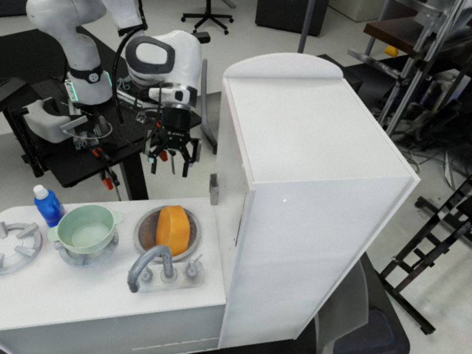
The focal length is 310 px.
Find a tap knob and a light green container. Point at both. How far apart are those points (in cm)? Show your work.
Tap knob: at (192, 264), depth ≈ 66.9 cm
Light green container: at (82, 232), depth ≈ 73.1 cm
Difference in the image plane ≈ 27.2 cm
Depth difference = 73.1 - 66.9 = 6.2 cm
Straight-line distance = √(difference in the image plane² + depth difference²) = √(27.2² + 6.2²) = 27.9 cm
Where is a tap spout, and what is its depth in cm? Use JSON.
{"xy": [134, 284], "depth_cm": 57.0}
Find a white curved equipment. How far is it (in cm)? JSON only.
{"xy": [38, 117], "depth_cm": 104.0}
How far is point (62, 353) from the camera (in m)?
0.784
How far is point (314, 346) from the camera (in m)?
1.034
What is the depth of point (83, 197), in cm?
191.6
